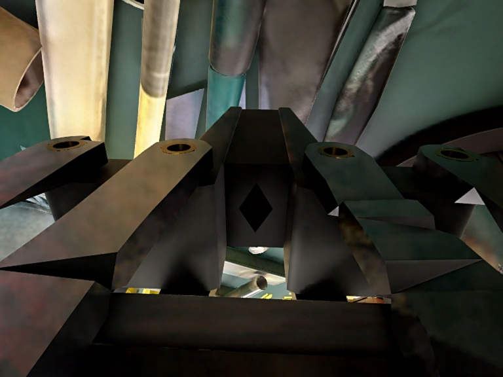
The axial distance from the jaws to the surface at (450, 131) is 10 centimetres.
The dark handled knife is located 11 centimetres from the end effector's fingertips.
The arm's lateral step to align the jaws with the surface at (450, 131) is 14 centimetres to the right.
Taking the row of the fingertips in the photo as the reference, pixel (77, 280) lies below it.
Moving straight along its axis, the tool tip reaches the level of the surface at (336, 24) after 6 centimetres.
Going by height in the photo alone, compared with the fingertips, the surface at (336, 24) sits higher.
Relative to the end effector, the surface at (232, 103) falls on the left.
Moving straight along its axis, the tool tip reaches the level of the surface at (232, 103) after 7 centimetres.
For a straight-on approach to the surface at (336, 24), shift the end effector 4 centimetres to the right and 4 centimetres up.
